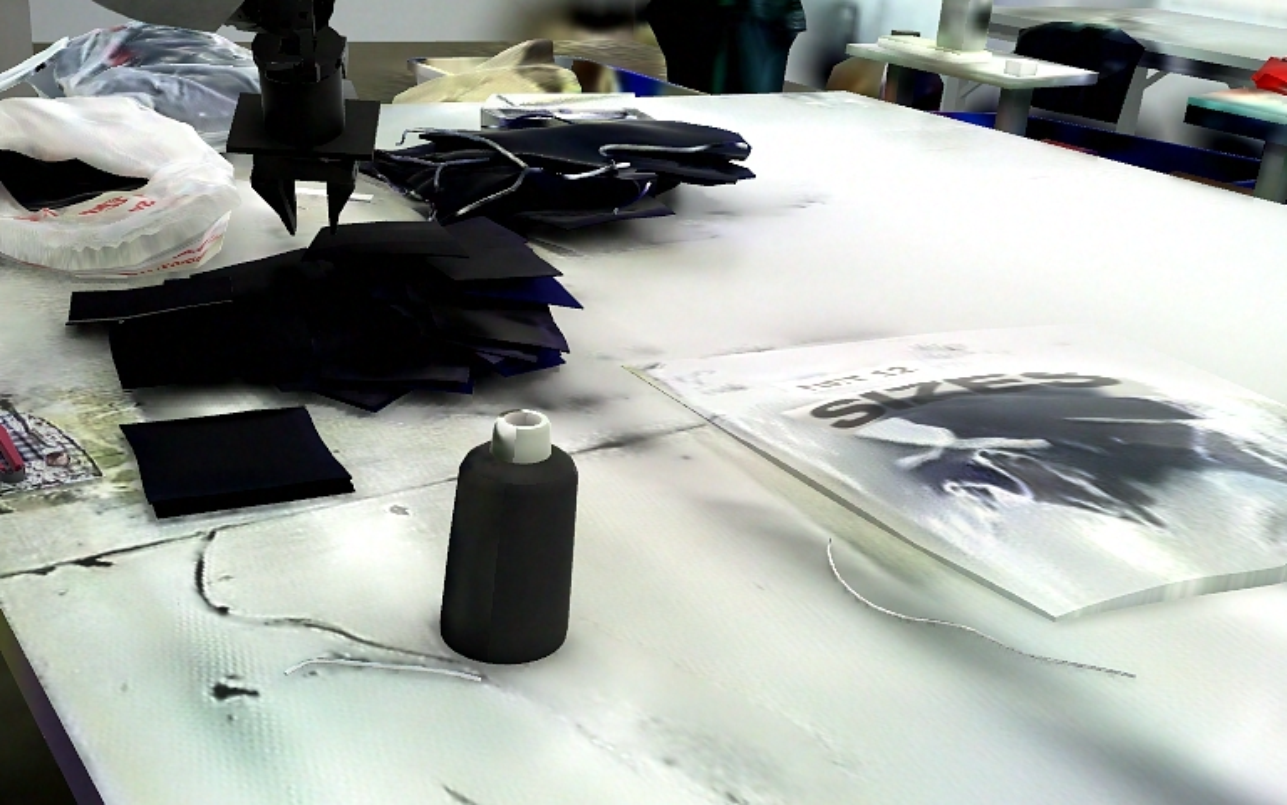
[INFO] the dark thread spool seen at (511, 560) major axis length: 119 millimetres
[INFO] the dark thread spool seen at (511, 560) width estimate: 57 millimetres
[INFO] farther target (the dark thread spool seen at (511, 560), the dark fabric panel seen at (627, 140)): The dark fabric panel
